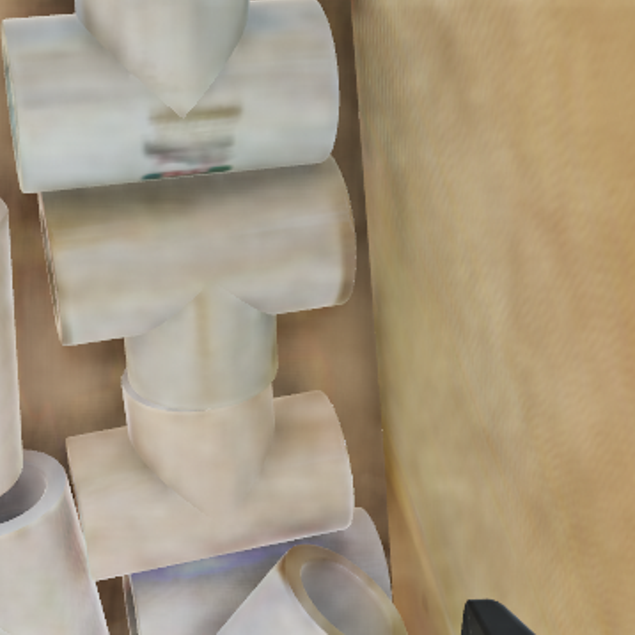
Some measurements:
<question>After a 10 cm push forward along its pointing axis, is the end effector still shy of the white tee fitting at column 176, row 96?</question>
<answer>Yes.</answer>
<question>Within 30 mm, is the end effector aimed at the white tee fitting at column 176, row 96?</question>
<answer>Yes.</answer>
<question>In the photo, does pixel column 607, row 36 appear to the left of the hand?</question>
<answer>No.</answer>
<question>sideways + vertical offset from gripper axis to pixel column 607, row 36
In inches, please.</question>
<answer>1.9 right and 1.6 up</answer>
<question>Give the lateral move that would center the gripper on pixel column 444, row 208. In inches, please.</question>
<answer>1.6 right</answer>
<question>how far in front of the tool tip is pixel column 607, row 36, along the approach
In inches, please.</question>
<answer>2.7</answer>
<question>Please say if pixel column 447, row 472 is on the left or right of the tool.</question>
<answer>right</answer>
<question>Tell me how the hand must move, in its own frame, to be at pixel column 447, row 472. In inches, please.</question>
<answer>1.8 right, 2.9 down and 5.2 forward</answer>
